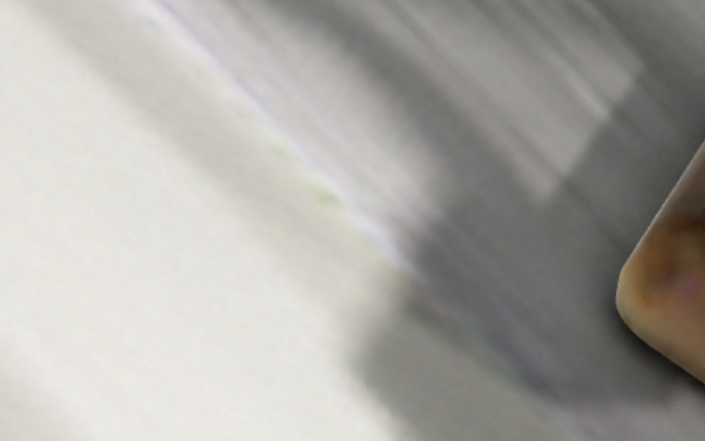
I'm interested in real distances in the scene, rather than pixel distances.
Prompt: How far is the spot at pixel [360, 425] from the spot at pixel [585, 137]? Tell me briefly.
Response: approx 0.069 m

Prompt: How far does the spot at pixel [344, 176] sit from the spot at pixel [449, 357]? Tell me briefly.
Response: ~0.023 m

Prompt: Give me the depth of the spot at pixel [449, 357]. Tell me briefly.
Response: About 0.387 m from the camera.

